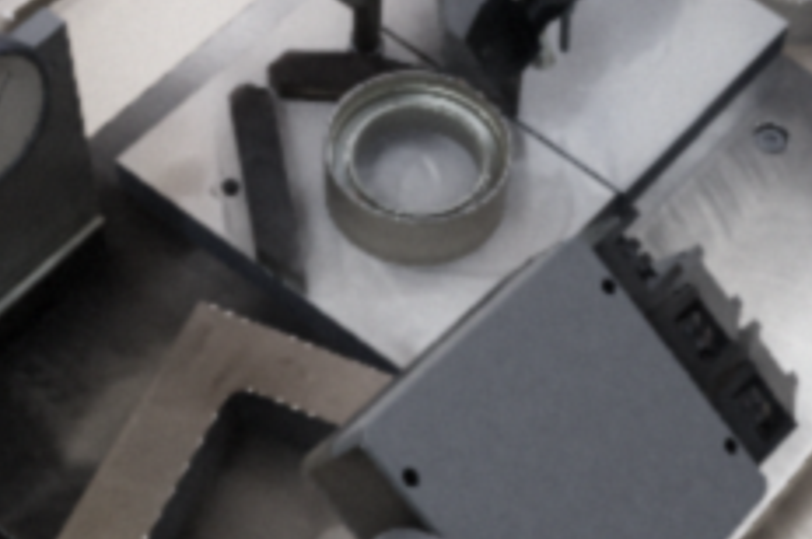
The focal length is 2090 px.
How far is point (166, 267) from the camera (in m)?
0.80
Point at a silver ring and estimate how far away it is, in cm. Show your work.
Position in the image: (386, 103)
Endpoints: (416, 70), (416, 266)
Size in the image = 266 - 70 = 196 px
True size: about 7.7 cm
Distance from the camera = focal length * true size / size in the image = 2090 * 7.7 / 196 = 82.1 cm
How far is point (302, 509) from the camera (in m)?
0.76
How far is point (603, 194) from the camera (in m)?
0.82
